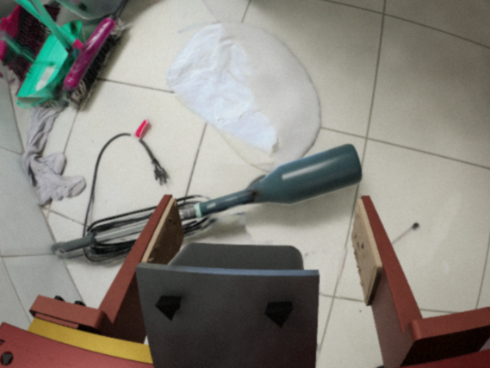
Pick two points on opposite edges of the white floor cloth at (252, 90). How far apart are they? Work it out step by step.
Physical span ≈ 30.1 cm
Edges: (216, 130), (290, 50)
Span in pixels = √((290 − 216)² + (130 − 50)²) = 109 px
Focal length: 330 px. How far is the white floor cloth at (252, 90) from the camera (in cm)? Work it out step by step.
Distance = focal length × physical span ÷ span in pixels = 330 × 30.1 ÷ 109 = 91.1 cm
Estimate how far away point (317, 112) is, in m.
0.857
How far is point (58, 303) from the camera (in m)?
0.071
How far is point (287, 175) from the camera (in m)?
0.710
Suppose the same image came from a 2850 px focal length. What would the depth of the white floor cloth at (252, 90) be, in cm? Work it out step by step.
Distance = focal length × physical span ÷ span in pixels = 2850 × 30.1 ÷ 109 = 787.0 cm
